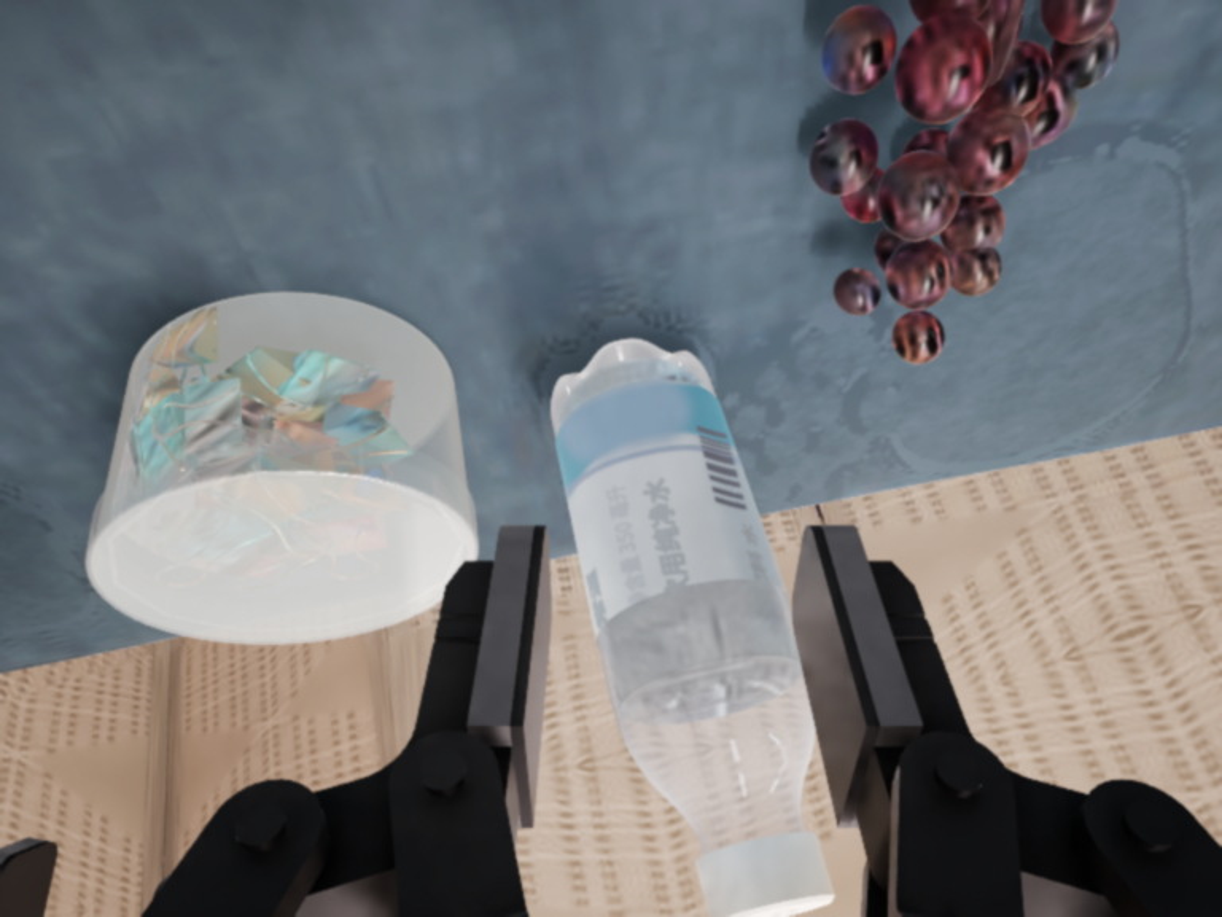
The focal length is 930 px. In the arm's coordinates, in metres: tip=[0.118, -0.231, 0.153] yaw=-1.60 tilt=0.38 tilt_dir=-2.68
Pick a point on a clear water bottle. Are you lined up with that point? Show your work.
Clear water bottle: pixel (691, 674)
Where the gripper would land: (543, 48)
Offset right in the picture ~ 0.014 m
Offset up in the picture ~ -0.093 m
Picture right, in the arm's axes = (cos(yaw), sin(yaw)) = (cos(-1.60), sin(-1.60)) = (-0.029, -1.000)
Picture up, in the arm's axes = (-sin(yaw), cos(yaw)) = (1.000, -0.029)
Move = offset right * picture right + offset up * picture up = 0.014 * (-0.029, -1.000) + (-0.093) * (1.000, -0.029) = (-0.093, -0.011) m
Target = tip + move = (0.118, -0.231) + (-0.093, -0.011) = (0.025, -0.242) m
Length of the move = sqrt((-0.093)**2 + (-0.011)**2) = 0.094 m
Lined up (within 0.02 m)? 0.094 >= 0.02, so no
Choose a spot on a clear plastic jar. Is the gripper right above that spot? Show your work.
Clear plastic jar: pixel (339, 339)
Where the gripper would land: (543, 48)
Offset right in the picture ~ -0.062 m
Offset up in the picture ~ -0.067 m
Picture right, in the arm's axes = (cos(yaw), sin(yaw)) = (cos(-1.60), sin(-1.60)) = (-0.029, -1.000)
Picture up, in the arm's axes = (-sin(yaw), cos(yaw)) = (1.000, -0.029)
Move = offset right * picture right + offset up * picture up = -0.062 * (-0.029, -1.000) + (-0.067) * (1.000, -0.029) = (-0.065, 0.064) m
Target = tip + move = (0.118, -0.231) + (-0.065, 0.064) = (0.053, -0.167) m
Length of the move = sqrt((-0.065)**2 + 0.064**2) = 0.091 m
Lined up (within 0.02 m)? 0.091 >= 0.02, so no
